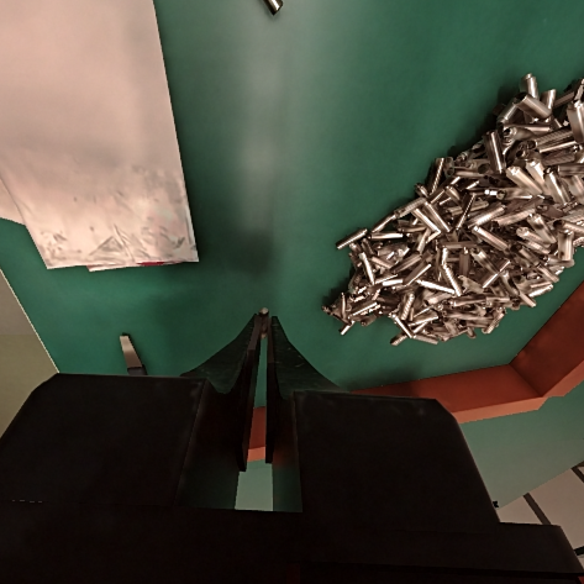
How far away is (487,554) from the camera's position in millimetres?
29

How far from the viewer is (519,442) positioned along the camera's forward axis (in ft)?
1.588

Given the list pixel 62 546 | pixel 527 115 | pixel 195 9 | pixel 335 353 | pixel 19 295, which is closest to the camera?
pixel 62 546

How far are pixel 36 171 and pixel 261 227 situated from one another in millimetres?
115

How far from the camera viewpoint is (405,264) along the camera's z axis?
15.9cm

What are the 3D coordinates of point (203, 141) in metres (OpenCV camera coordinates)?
(-0.046, -0.078, 0.113)

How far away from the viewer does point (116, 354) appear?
201mm

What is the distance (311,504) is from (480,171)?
0.163 m

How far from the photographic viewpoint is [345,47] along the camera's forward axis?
100 millimetres

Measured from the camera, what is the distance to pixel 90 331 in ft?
0.594

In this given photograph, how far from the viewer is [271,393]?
85mm

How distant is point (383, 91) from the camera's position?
11.4 cm

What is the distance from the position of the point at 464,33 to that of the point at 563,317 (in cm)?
25.8

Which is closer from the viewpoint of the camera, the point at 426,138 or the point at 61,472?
the point at 61,472

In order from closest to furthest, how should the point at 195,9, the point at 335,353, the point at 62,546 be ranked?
the point at 62,546 → the point at 195,9 → the point at 335,353

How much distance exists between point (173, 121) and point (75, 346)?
7.19 inches

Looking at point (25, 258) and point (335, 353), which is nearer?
point (25, 258)

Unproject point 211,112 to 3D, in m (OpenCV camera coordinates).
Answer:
(-0.040, -0.087, 0.106)

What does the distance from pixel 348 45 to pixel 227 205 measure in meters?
0.094

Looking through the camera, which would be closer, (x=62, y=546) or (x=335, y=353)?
(x=62, y=546)

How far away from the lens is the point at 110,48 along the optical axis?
0.083 meters

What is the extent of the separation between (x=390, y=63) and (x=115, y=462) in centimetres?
16.1

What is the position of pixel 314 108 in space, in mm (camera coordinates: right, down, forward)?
(9, -93, 113)
